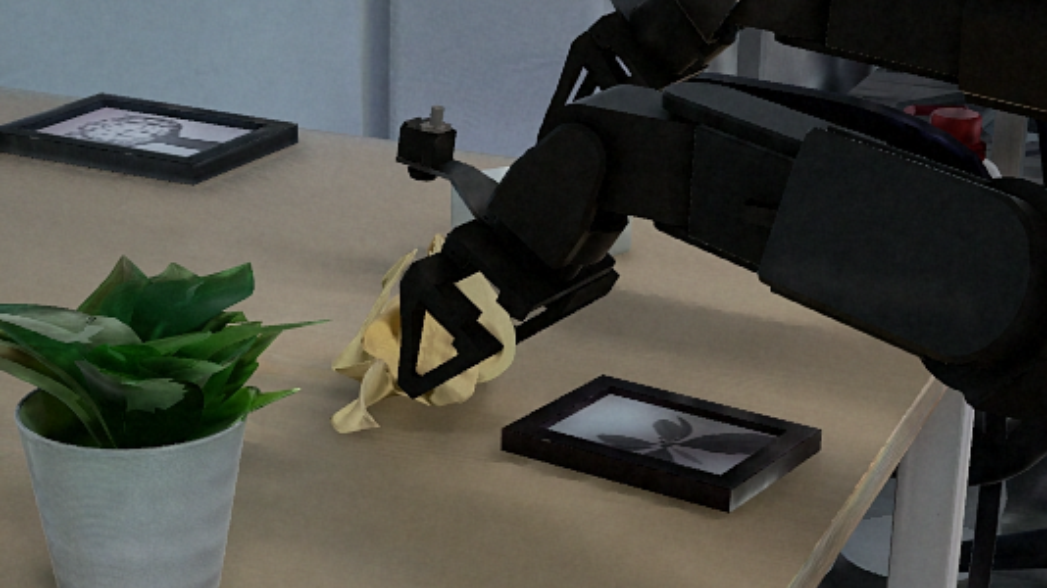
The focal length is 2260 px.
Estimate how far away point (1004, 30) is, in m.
1.450
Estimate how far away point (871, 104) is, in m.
2.041
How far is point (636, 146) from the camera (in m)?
1.222
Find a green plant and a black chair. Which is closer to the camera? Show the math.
Green plant: pixel (153, 373), depth ≈ 105.0 cm
Black chair: pixel (1008, 436), depth ≈ 221.2 cm
Compare the depths: 105.0 < 221.2
Answer: green plant
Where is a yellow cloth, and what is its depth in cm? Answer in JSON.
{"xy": [351, 361], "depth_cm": 138.0}
